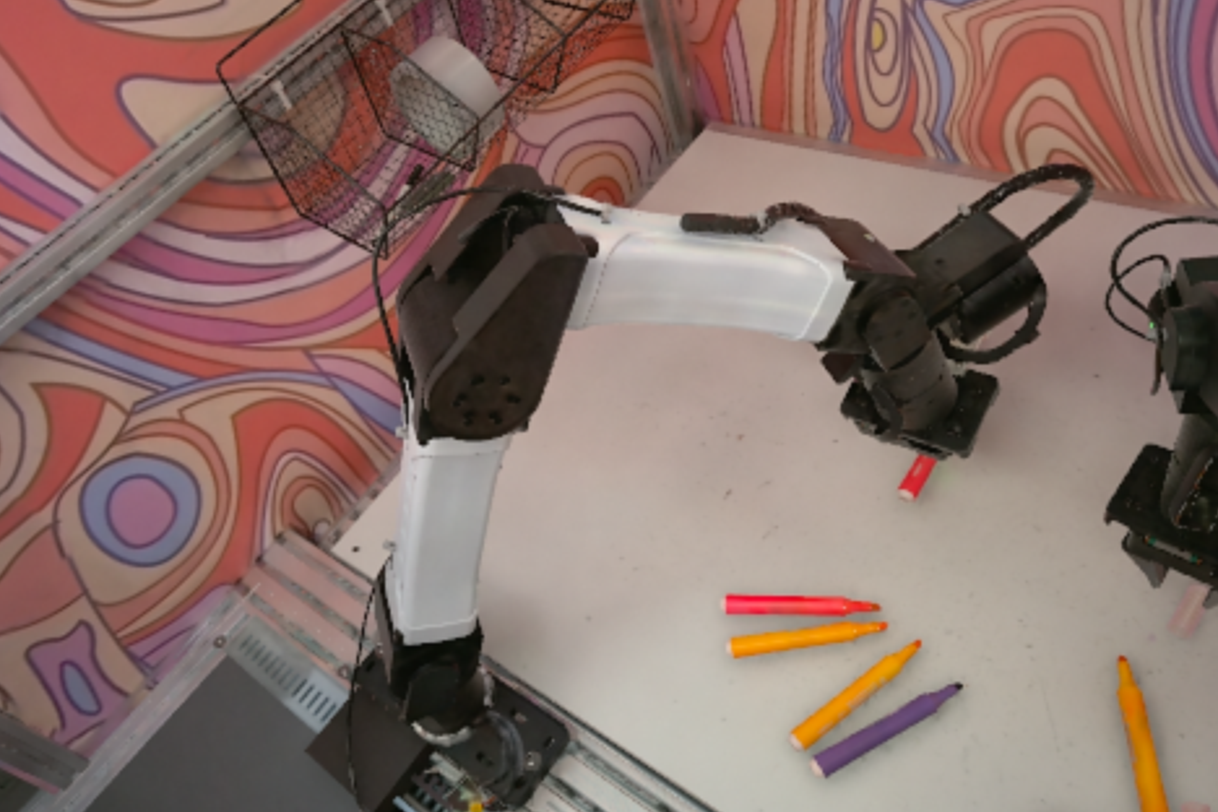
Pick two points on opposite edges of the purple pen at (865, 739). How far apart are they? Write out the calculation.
Physical size ≈ 12.3 cm
Edge pixels: (812, 770), (962, 685)
Apparent size = sqrt((962 - 812)^2 + (770 - 685)^2) = 172 px
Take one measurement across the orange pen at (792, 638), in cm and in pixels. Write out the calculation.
Physical size ≈ 12.2 cm
Edge pixels: (726, 648), (887, 626)
Apparent size = sqrt((887 - 726)^2 + (648 - 626)^2) = 162 px
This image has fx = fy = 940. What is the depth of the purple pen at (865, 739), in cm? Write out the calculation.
Depth = focal length * physical size / apparent size = 940 * 12.3 / 172 = 67.2 cm
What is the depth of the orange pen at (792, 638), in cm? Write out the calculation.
Depth = focal length * physical size / apparent size = 940 * 12.2 / 162 = 70.8 cm
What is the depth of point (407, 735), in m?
0.760
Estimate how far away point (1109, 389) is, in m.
0.791
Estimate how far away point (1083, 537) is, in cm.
71.6
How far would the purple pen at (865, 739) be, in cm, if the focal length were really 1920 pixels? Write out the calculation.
Depth = focal length * physical size / apparent size = 1920 * 12.3 / 172 = 137.3 cm
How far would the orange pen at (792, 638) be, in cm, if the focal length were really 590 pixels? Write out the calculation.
Depth = focal length * physical size / apparent size = 590 * 12.2 / 162 = 44.4 cm
